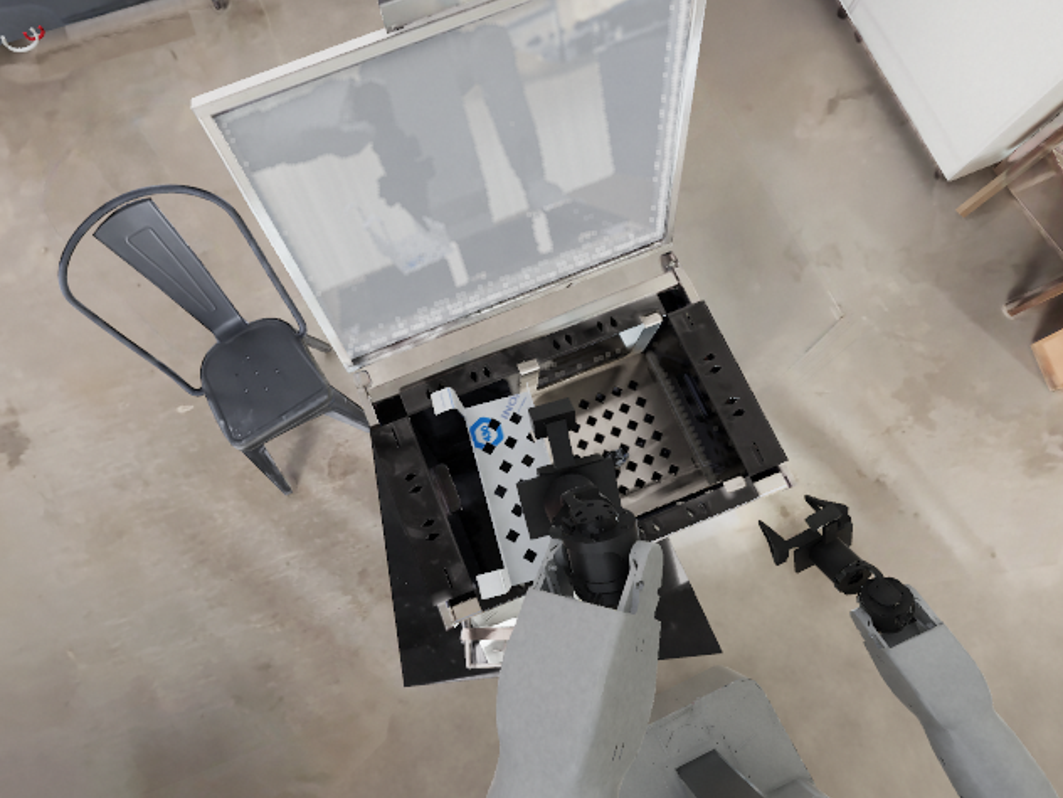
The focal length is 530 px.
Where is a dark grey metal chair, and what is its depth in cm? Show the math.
Position in the image: (285, 384)
Edge pixels: (176, 382), (273, 272)
Apparent span = sqrt((273 - 176)^2 + (382 - 272)^2) = 147 px
Physical span ≈ 41.3 cm
Distance = focal length * physical span / apparent span = 530 * 41.3 / 147 = 148.9 cm
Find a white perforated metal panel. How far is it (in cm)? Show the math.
Position in the image: (527, 571)
Edge pixels: (484, 404), (528, 580)
Apparent span = sqrt((528 - 484)^2 + (580 - 404)^2) = 181 px
Physical span ≈ 22.9 cm
Distance = focal length * physical span / apparent span = 530 * 22.9 / 181 = 67.1 cm
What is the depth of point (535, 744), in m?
0.378
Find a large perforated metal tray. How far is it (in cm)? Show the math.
Position in the image: (602, 376)
Edge pixels: (595, 367), (651, 509)
Apparent span = sqrt((651 - 595)^2 + (509 - 367)^2) = 153 px
Physical span ≈ 24.1 cm
Distance = focal length * physical span / apparent span = 530 * 24.1 / 153 = 83.5 cm
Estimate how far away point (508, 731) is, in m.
0.397
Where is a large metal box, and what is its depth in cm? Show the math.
Position in the image: (483, 174)
Edge pixels: (259, 223), (699, 51)
Apparent span = sqrt((699 - 259)^2 + (223 - 51)^2) = 472 px
Physical span ≈ 51.6 cm
Distance = focal length * physical span / apparent span = 530 * 51.6 / 472 = 57.9 cm
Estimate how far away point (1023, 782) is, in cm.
69.9
